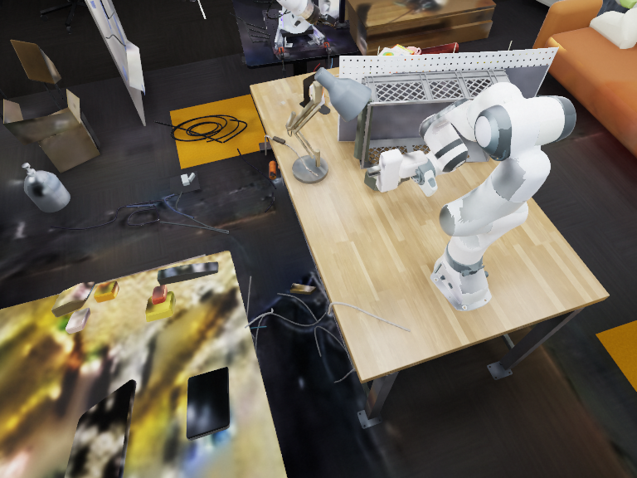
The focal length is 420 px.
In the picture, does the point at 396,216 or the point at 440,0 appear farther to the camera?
the point at 440,0

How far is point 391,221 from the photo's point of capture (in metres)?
1.632

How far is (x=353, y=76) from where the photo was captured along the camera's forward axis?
162.0 centimetres

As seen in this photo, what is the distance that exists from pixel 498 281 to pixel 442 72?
80.1cm

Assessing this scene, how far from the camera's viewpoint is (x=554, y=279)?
1.484m

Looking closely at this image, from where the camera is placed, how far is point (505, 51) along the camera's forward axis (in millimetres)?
1561

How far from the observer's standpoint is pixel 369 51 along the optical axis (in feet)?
11.071

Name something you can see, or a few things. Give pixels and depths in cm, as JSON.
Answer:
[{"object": "desk lamp", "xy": [355, 94], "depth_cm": 135.4}, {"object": "open carton", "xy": [69, 148], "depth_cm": 270.7}]

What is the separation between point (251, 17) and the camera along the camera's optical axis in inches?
97.11

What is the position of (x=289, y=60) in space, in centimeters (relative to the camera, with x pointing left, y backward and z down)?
(15.1, -223.8, -94.1)

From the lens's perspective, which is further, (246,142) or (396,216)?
(246,142)

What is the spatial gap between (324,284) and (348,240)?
203 mm

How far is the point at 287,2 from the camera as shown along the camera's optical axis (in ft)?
5.746

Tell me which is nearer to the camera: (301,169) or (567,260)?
(567,260)

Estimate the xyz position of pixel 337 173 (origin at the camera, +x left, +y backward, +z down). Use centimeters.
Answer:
(-8.2, -177.6, -27.3)

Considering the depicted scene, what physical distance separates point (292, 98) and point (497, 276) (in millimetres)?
1250

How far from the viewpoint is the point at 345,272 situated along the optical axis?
4.951ft

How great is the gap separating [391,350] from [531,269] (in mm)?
604
